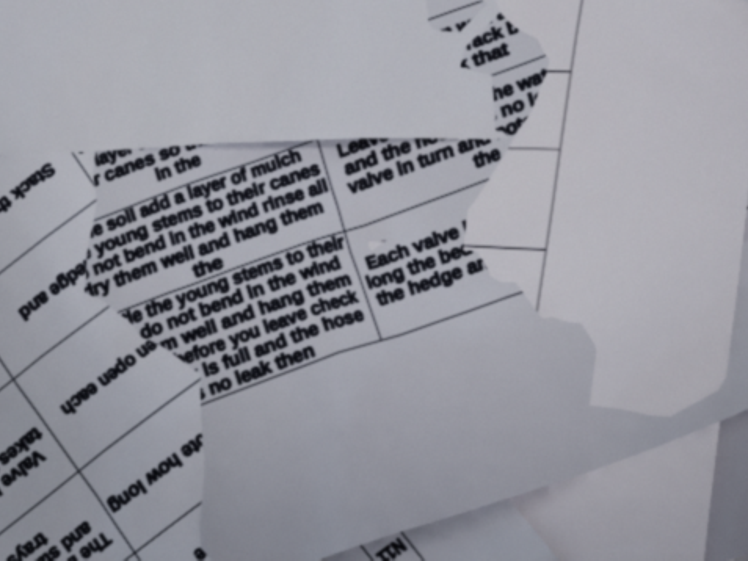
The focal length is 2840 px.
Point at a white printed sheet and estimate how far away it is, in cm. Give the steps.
Position in the image: (403, 345)
Endpoints: (394, 138), (517, 495)
Size in the image = √((517 - 394)² + (495 - 138)²) = 378 px
True size ≈ 5.8 cm
Depth = focal length · true size / size in the image = 2840 · 5.8 / 378 = 43.6 cm
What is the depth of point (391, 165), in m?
0.43
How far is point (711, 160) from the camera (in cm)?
41.6
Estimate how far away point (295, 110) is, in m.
0.43
